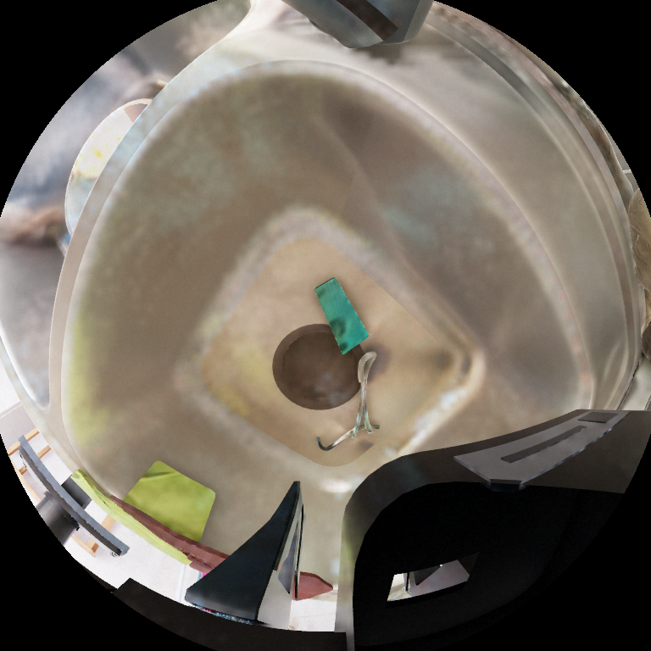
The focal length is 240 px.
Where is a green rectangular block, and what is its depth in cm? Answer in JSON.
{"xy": [343, 325], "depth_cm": 22.5}
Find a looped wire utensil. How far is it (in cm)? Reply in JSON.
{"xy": [364, 372], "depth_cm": 23.9}
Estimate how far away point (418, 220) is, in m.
0.120
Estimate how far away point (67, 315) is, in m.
0.065
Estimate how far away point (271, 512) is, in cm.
19.5
